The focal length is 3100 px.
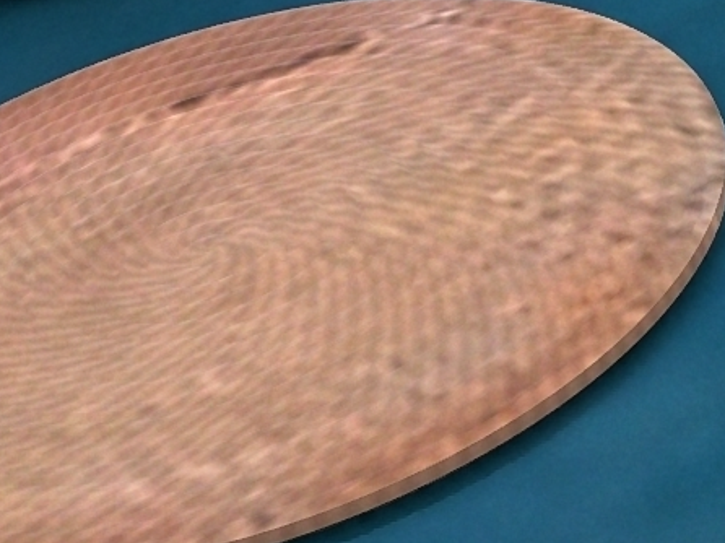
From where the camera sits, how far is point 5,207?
501 millimetres

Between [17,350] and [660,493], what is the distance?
11.2 cm

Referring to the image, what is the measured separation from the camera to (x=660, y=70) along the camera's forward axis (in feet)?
1.59

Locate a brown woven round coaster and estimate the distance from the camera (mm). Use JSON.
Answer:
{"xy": [412, 199], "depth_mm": 469}

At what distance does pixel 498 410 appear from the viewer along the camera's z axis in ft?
1.36

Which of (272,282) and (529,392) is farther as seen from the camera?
(272,282)

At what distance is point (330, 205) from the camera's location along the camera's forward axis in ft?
1.56

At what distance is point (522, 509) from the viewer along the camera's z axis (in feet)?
1.32

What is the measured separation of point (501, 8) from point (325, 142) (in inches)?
1.76

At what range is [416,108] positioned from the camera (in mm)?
495

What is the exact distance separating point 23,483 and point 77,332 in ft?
0.12

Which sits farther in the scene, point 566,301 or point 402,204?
point 402,204

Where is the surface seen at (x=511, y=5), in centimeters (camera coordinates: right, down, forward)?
(2.5, -4.4, 51.7)

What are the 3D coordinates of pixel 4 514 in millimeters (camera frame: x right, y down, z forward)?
(-49, 33, 423)

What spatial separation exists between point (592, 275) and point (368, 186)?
5.2cm

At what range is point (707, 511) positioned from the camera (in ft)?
1.28

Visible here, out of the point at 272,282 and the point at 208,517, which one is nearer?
the point at 208,517

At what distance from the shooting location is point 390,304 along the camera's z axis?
44.5 cm
